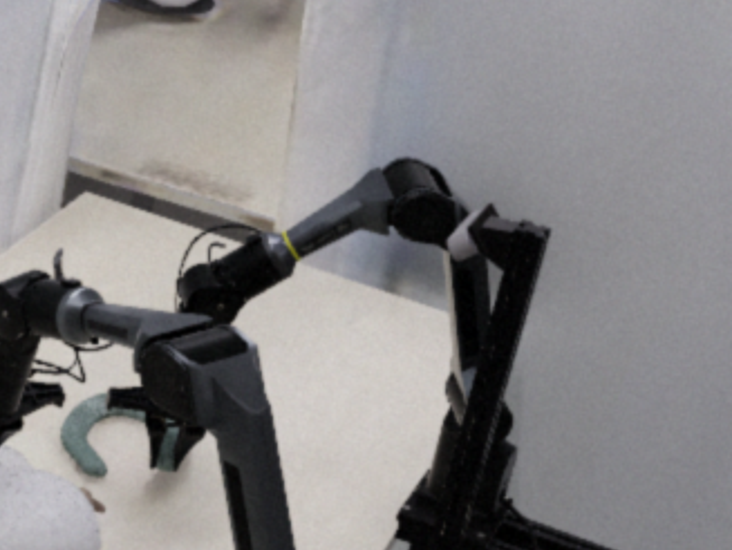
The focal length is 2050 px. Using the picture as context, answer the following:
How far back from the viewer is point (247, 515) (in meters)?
1.851

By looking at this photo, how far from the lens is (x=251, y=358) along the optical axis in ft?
6.170

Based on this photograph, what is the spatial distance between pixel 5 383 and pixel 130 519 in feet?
1.111

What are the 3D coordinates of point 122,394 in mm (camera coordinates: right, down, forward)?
(-279, 136, 2333)

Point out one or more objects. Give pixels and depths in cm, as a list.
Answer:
- green scarf (72, 439): 245.8 cm
- plush snowman (12, 535): 207.2 cm

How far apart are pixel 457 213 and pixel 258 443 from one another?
1.662 ft

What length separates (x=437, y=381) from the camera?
2844 millimetres

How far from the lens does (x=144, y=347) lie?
1.880 meters

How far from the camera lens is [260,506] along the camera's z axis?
6.046 ft

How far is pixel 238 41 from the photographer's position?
12.901ft

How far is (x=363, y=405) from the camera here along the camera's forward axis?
2.734 metres

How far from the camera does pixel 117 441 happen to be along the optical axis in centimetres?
251.5

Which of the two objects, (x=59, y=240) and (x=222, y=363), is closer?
(x=222, y=363)

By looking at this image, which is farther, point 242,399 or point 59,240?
point 59,240

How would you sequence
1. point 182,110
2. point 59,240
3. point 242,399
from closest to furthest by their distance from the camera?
point 242,399
point 59,240
point 182,110

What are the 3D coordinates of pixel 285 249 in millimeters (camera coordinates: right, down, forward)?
(-88, -28, 2256)

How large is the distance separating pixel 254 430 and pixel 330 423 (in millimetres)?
836

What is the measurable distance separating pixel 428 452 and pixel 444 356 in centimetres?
28.5
